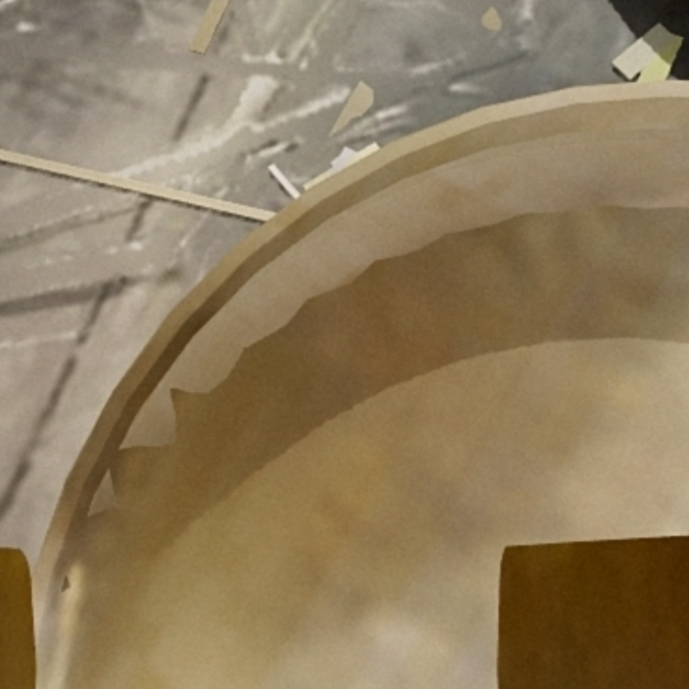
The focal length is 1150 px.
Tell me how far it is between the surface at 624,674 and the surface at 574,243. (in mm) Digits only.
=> 124
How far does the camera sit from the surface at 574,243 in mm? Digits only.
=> 178
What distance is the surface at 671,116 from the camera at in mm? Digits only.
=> 158
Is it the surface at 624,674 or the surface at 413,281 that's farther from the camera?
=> surface at 413,281
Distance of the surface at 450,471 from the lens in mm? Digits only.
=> 171
